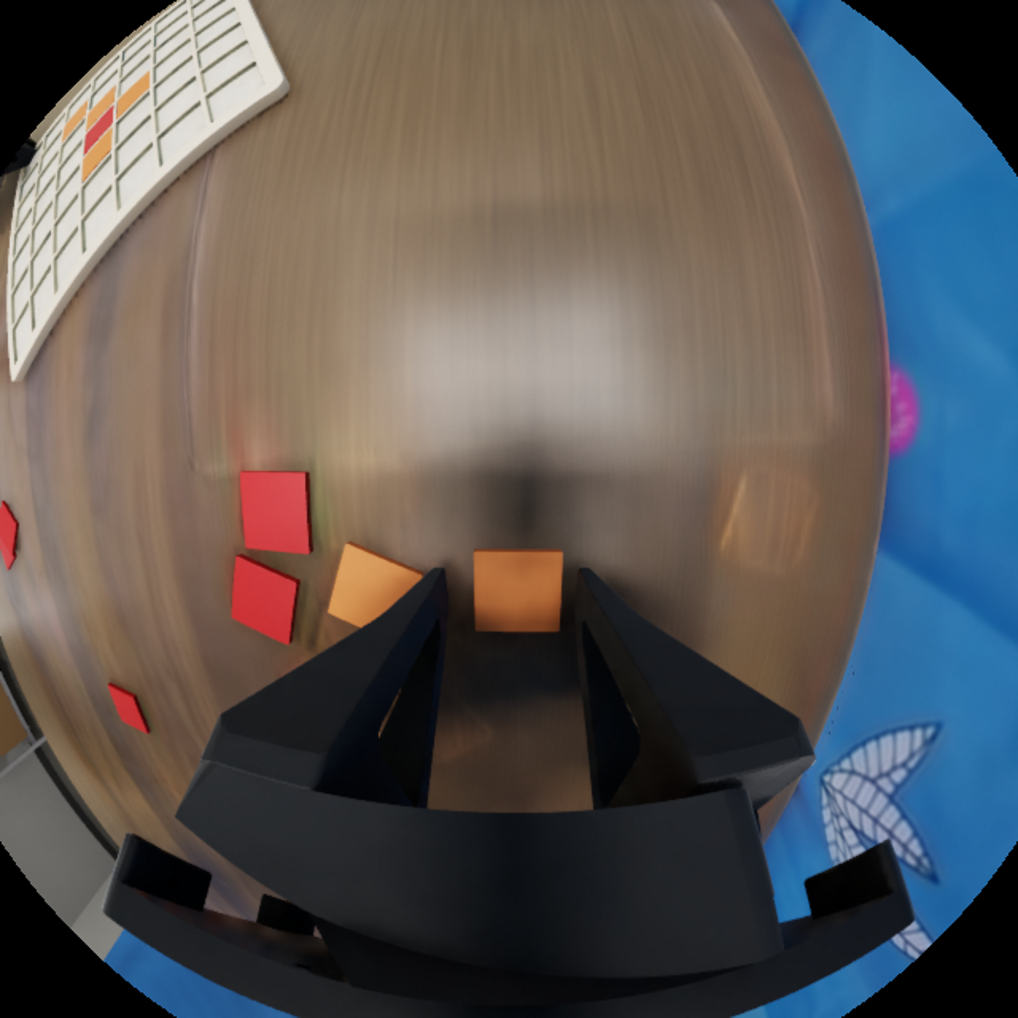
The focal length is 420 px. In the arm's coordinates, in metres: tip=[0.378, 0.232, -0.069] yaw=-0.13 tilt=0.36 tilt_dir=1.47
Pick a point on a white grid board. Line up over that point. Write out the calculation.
White grid board: pixel (236, 123)
Where the gripper would land: (511, 580)
Error right in the picture ≈ -0.109 m
Error up in the picture ≈ 0.176 m
Picture right, in the arm's axes = (cos(yaw), sin(yaw)) = (cos(-0.13), sin(-0.13)) = (0.992, -0.130)
Picture up, in the arm's axes = (-sin(yaw), cos(yaw)) = (0.130, 0.992)
Move = error right · picture right + error up · picture up = -0.109 · (0.992, -0.130) + 0.176 · (0.130, 0.992) = (-0.085, 0.189) m
New position = tip + move = (0.378, 0.232) + (-0.085, 0.189) = (0.293, 0.421) m
Length of the move = √((-0.085)² + 0.189²) = 0.207 m
Lined up already (within 0.02 m)? 0.207 ≥ 0.02, so no
